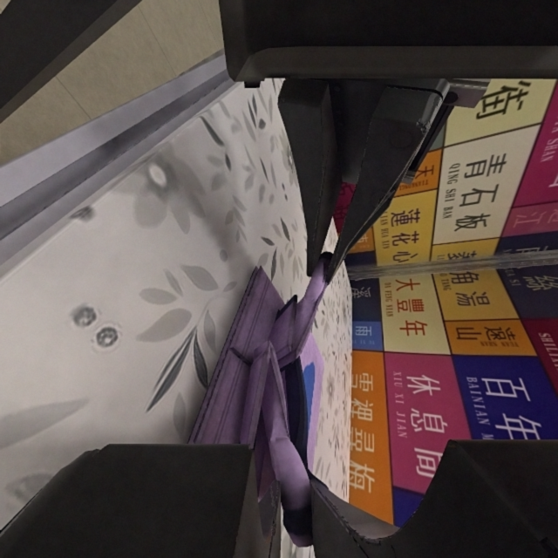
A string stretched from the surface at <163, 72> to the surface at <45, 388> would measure 58 inches.
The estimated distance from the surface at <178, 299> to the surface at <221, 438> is 4 inches.
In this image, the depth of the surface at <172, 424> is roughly 5 inches.
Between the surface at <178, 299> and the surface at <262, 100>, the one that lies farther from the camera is the surface at <262, 100>.
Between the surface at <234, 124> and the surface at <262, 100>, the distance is 4 inches.
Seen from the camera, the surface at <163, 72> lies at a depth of 43 inches.
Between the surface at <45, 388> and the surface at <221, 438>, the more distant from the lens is the surface at <221, 438>.
